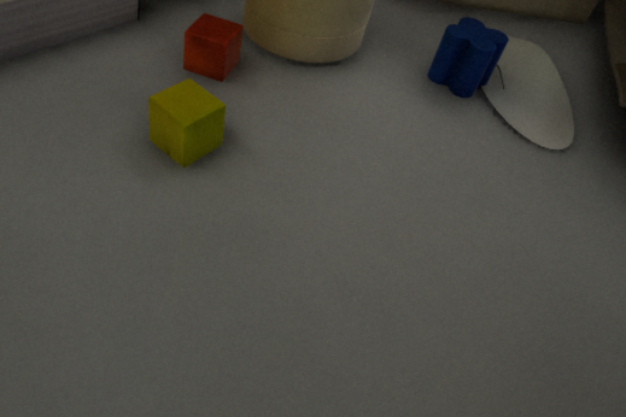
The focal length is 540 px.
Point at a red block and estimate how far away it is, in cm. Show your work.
Location: (220, 40)
Opposite edges: (202, 75), (221, 18)
Size in pixels = sqrt((221 - 202)^2 + (75 - 18)^2) = 60 px
Physical size ≈ 4.0 cm
Depth = focal length * physical size / size in pixels = 540 * 4.0 / 60 = 36.0 cm
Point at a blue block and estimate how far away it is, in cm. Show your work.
Location: (455, 57)
Opposite edges: (449, 90), (482, 23)
Size in pixels = sqrt((482 - 449)^2 + (90 - 23)^2) = 75 px
Physical size ≈ 5.1 cm
Depth = focal length * physical size / size in pixels = 540 * 5.1 / 75 = 36.7 cm
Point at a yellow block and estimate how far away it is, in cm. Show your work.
Location: (173, 115)
Opposite edges: (166, 88), (207, 153)
Size in pixels = sqrt((207 - 166)^2 + (153 - 88)^2) = 77 px
Physical size ≈ 4.2 cm
Depth = focal length * physical size / size in pixels = 540 * 4.2 / 77 = 29.5 cm
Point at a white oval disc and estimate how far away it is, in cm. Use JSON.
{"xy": [543, 95], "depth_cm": 38.3}
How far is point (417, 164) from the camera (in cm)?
32.1
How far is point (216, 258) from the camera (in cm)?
25.6
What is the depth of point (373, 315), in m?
0.243
